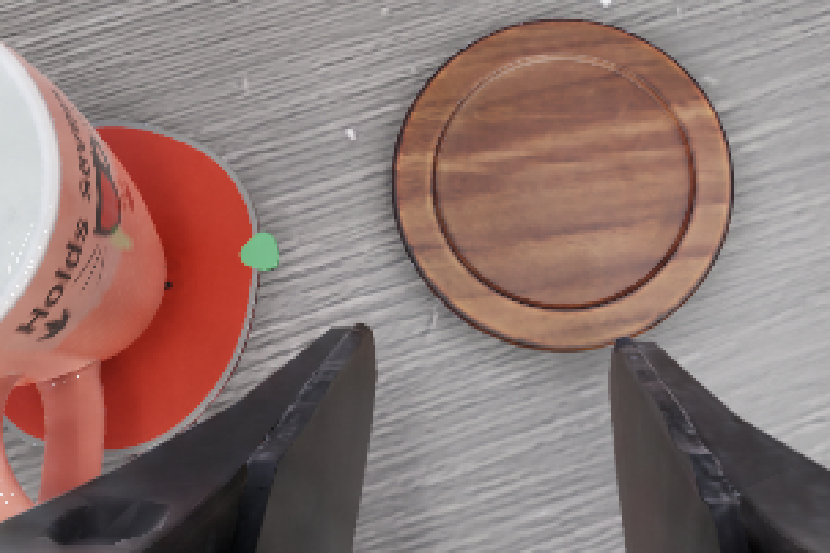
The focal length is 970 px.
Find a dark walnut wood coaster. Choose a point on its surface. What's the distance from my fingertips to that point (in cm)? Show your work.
Where the fingertips would meet: at (487, 322), depth ≈ 14.2 cm
Dark walnut wood coaster: at (502, 187), depth ≈ 25.4 cm
Ahead = object depth - fingertip depth = 25.4 - 14.2 = 11.2 cm
Right of the fingertips ≈ 0.0 cm
Down from the fingertips ≈ -3.2 cm
Distance = sqrt(ahead^2 + right^2 + down^2) = sqrt(11.2^2 + 0.0^2 + (-3.2)^2) = 11.6 cm
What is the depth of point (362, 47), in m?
0.27
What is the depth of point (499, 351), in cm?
25.4
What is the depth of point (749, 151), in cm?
26.4
